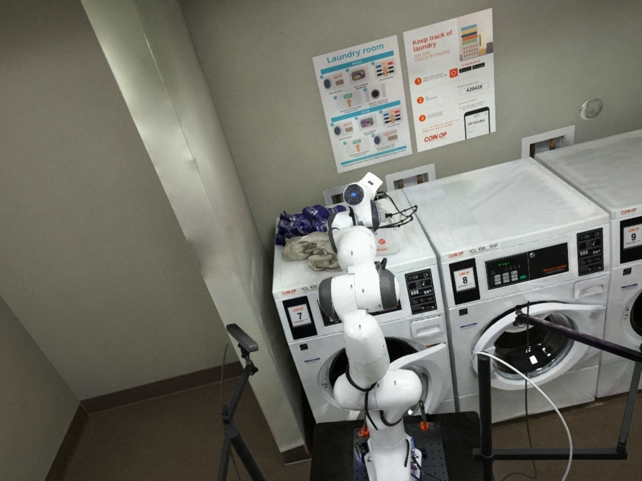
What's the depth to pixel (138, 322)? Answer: 2.80 m.
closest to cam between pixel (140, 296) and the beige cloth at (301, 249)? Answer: The beige cloth at (301, 249).
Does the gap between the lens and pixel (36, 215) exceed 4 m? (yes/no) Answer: No.
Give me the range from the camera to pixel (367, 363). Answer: 1.19 m.
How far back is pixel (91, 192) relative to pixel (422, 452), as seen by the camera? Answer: 0.83 m.
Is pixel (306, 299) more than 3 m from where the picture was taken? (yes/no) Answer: No.
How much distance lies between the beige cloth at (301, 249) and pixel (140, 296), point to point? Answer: 1.25 m.
